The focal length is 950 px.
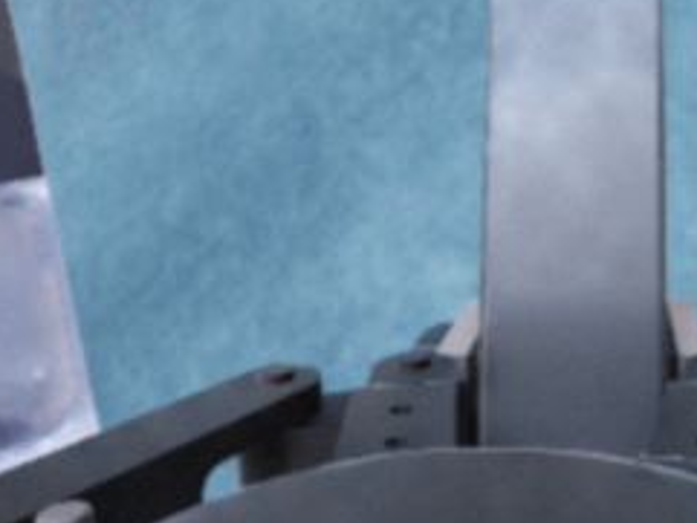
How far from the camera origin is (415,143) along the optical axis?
0.392m

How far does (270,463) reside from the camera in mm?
136

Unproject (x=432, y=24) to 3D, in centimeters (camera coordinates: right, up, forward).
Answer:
(3.7, 10.0, 40.4)

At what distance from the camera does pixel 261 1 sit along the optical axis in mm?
479

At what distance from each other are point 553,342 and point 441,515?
0.096 metres

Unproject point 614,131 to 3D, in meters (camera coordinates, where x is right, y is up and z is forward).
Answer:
(0.040, 0.020, 0.137)

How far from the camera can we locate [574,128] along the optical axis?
13.8 centimetres

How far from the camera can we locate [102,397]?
1.537ft

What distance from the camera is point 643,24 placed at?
0.140 m

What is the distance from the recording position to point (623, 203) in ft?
0.441

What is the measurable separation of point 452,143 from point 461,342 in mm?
237

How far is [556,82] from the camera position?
141mm

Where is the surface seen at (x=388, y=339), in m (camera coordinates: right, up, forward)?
(0.018, -0.030, 0.373)

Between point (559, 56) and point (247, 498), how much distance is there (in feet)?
0.355

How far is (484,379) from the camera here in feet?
0.449
